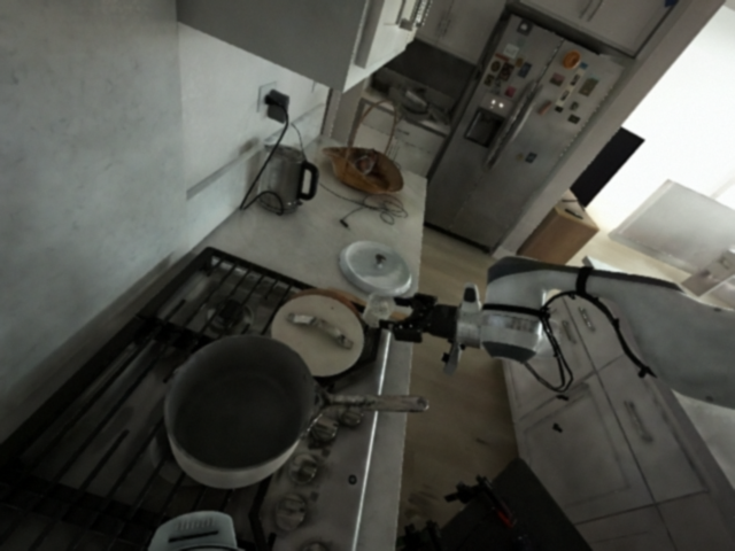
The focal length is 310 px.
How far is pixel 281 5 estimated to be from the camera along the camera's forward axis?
456mm

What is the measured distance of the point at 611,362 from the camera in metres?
1.35

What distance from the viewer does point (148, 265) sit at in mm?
662

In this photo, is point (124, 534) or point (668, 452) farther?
point (668, 452)

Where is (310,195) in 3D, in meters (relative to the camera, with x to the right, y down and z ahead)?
(-0.186, -0.262, 1.025)

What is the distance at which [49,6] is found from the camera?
328mm

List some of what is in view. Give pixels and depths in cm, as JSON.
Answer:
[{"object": "black stovetop grate", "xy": [37, 486], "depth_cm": 39.7}, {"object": "white saucepan", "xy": [214, 437], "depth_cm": 48.5}]

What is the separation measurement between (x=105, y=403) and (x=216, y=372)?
188 mm

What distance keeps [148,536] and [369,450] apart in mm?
345

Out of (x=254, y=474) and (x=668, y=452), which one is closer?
(x=254, y=474)

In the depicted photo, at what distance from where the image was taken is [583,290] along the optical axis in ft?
1.50

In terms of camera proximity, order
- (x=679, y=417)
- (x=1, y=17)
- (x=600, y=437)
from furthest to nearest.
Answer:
(x=600, y=437) → (x=679, y=417) → (x=1, y=17)

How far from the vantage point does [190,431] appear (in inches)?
18.93

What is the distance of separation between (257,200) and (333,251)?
0.32 meters

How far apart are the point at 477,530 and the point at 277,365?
0.63 m

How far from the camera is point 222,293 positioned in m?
0.76

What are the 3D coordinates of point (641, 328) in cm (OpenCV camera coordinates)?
(33.6, 6.5, 38.3)

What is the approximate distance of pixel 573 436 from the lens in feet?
4.56
